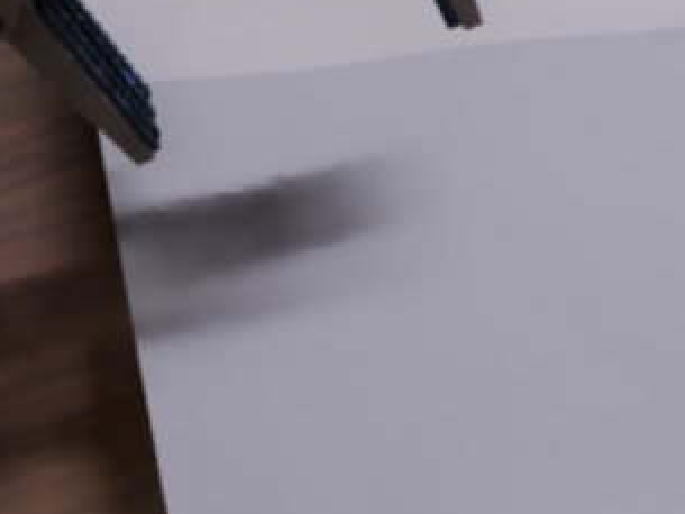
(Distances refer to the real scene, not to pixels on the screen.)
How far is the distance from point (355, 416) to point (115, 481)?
61 mm

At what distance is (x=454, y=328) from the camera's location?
375 mm

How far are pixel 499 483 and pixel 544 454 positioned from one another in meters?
0.012

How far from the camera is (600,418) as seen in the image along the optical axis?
36.4 cm

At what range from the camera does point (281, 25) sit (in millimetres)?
427

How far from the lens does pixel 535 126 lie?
41.1cm

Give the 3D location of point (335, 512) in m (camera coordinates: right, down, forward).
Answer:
(-0.001, 0.053, 0.348)

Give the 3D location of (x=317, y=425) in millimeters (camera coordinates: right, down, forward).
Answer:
(-5, 36, 360)

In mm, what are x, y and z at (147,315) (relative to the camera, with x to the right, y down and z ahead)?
(-43, 13, 373)

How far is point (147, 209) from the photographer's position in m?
0.389

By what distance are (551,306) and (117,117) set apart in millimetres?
107

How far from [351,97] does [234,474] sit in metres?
0.108

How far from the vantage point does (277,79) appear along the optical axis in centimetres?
41.6

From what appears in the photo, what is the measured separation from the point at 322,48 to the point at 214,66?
0.093 ft

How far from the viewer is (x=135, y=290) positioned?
1.233 ft

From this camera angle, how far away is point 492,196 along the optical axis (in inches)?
15.62

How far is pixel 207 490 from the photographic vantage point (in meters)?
0.350

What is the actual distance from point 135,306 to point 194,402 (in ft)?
0.090
